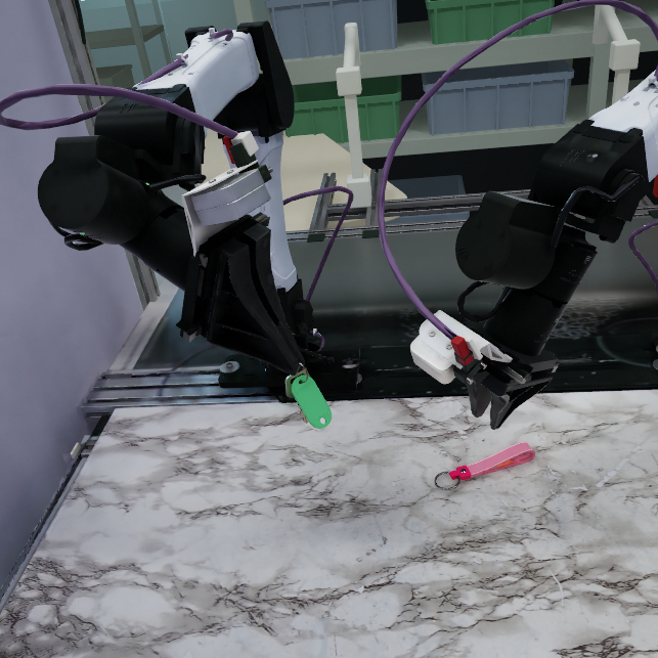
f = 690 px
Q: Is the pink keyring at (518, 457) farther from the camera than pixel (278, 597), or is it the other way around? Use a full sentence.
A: Of the pink keyring at (518, 457) and pixel (278, 597), the one with the larger depth is the pink keyring at (518, 457).
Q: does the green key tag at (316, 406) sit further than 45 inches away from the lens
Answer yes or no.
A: No
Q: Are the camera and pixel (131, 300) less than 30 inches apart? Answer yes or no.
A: No
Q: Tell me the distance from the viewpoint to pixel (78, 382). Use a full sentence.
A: Seen from the camera, pixel (78, 382) lies at a depth of 40.2 inches.
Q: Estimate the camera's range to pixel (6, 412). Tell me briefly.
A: Measured from the camera, pixel (6, 412) is 33.1 inches away.
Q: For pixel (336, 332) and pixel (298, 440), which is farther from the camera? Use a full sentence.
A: Of pixel (336, 332) and pixel (298, 440), the one farther from the camera is pixel (336, 332).
